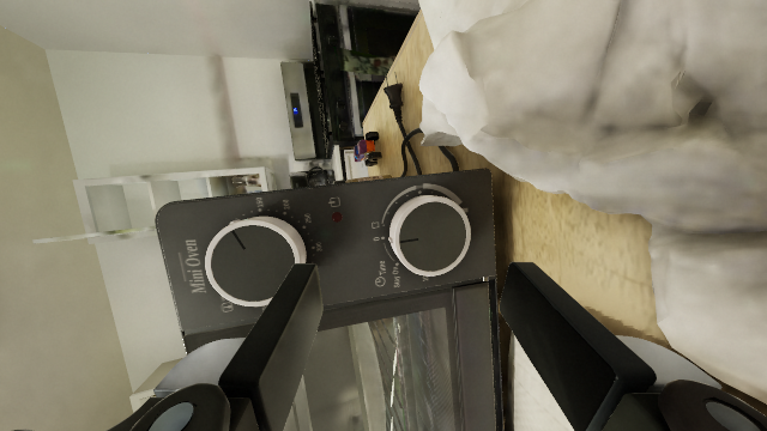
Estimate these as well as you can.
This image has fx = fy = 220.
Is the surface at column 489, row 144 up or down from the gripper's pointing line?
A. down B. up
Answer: B
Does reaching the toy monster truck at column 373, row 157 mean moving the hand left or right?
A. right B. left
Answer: B
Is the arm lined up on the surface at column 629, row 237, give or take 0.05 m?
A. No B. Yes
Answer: A
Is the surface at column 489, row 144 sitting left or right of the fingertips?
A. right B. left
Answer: A
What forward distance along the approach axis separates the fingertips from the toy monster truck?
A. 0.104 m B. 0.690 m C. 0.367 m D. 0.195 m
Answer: C
